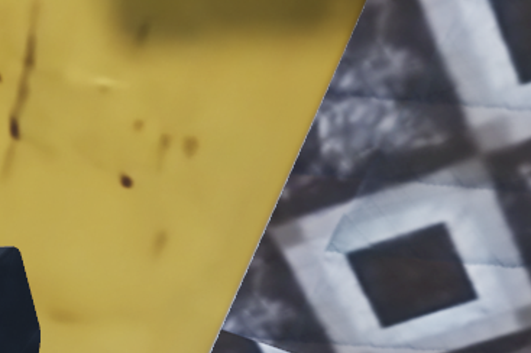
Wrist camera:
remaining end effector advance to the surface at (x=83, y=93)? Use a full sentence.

Ignoring sideways offset, the surface at (x=83, y=93) is ahead of the fingertips along the tool axis by 4.9 in.

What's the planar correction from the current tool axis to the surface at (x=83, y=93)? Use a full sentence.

To center the surface at (x=83, y=93) on the tool axis, the gripper moves 3.1 in left and 2.0 in down.

